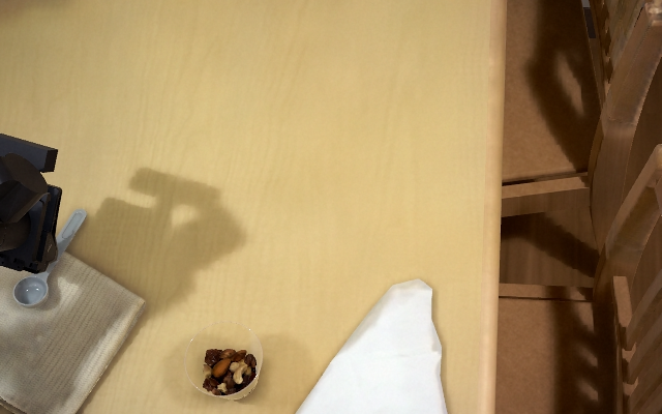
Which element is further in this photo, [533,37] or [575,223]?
[575,223]

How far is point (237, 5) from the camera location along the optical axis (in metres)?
1.832

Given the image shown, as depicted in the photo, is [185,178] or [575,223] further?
[575,223]

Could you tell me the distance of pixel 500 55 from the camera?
5.748 feet

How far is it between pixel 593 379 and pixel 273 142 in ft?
1.808

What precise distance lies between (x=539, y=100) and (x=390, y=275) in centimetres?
55.4

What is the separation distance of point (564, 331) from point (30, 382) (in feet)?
2.406

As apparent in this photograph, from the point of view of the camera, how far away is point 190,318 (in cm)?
165.3

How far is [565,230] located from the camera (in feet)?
8.082

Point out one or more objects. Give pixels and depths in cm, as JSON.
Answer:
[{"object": "utensil", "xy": [26, 293], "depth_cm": 167.7}, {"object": "clear cup", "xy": [231, 334], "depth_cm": 159.2}]

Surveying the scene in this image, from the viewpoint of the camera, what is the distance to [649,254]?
2424 millimetres

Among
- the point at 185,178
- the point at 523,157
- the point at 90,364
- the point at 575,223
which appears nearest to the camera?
the point at 90,364

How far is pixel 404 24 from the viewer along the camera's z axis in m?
1.786

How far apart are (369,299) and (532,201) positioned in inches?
19.75

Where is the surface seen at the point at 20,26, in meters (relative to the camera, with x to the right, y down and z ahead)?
(-0.414, -0.241, 1.863)

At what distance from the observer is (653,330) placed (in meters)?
1.645

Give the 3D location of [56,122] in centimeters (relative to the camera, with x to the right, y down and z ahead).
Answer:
(-35.2, -10.8, 179.2)

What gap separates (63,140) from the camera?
1.780 metres
